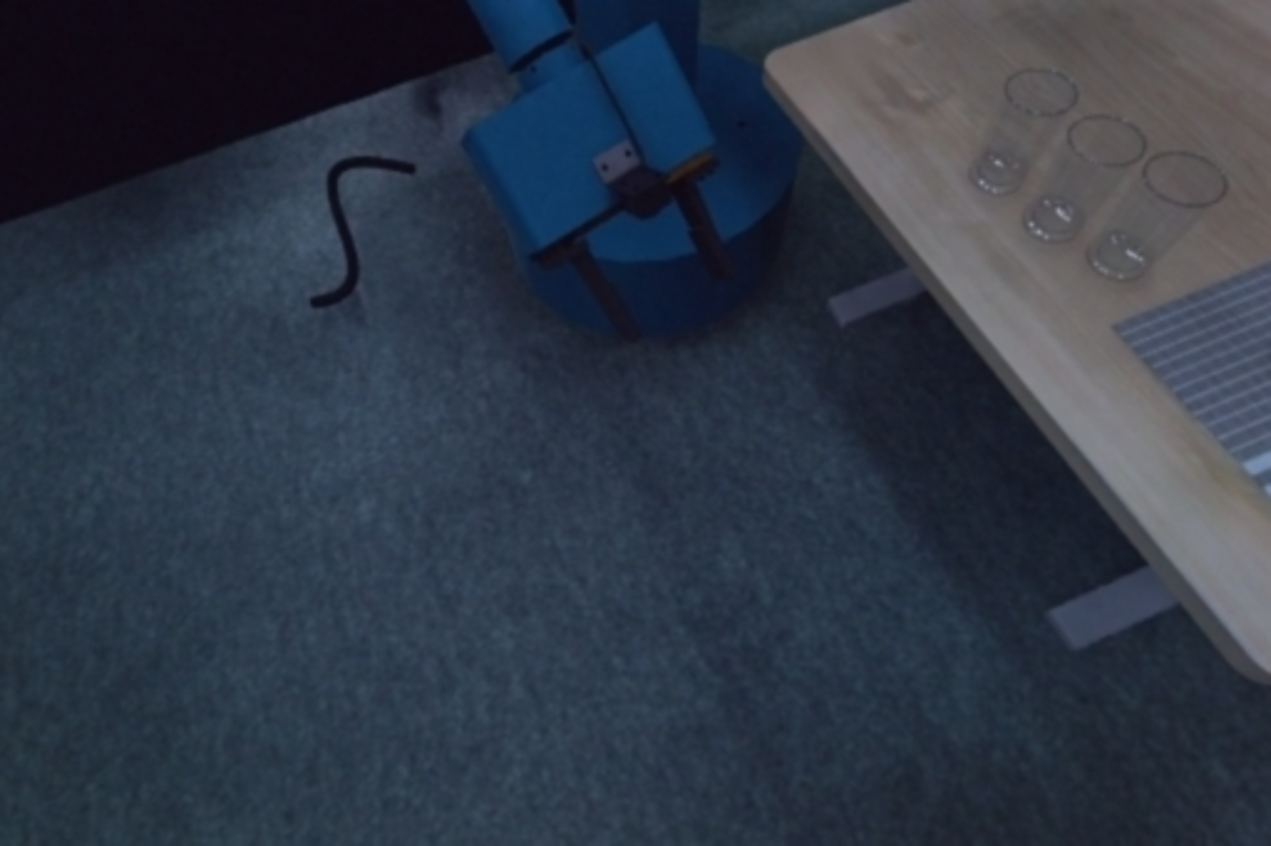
Operator: Judging by the image, how wide do you think the clear glass tumbler at x=1071, y=172 is?
Robot: 6.2 centimeters
Operator: What's the camera depth reading for the clear glass tumbler at x=1071, y=172?
Robot: 65.5 centimeters
